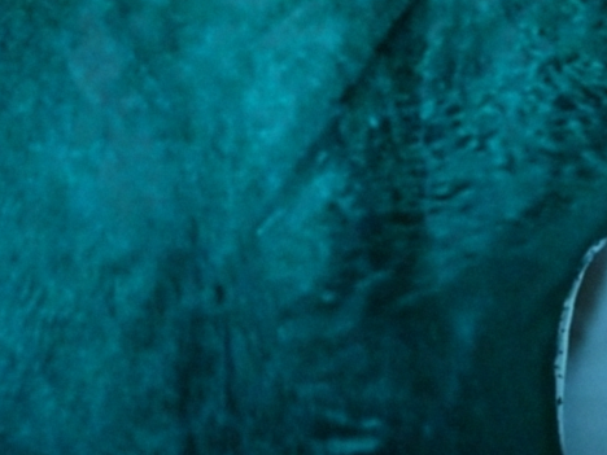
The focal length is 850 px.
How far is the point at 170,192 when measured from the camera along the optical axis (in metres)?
0.059

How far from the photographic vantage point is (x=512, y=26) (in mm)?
59

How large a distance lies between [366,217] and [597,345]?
0.044 meters

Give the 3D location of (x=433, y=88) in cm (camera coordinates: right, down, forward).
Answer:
(0.9, -1.0, 6.0)

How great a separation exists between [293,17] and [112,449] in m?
0.032

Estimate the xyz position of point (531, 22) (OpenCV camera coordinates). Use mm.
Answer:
(16, -14, 59)

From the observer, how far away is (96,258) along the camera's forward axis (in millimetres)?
58

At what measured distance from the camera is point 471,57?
0.196 feet

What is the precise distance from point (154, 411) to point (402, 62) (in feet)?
0.097

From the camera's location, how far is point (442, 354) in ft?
0.186

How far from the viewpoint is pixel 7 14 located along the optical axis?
0.202 feet

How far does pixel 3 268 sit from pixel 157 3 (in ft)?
0.070

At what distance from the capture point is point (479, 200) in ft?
0.191

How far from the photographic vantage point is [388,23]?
6.1 centimetres

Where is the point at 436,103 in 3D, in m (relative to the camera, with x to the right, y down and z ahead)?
(0.009, -0.009, 0.060)

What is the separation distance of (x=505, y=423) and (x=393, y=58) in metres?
0.026

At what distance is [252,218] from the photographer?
58mm
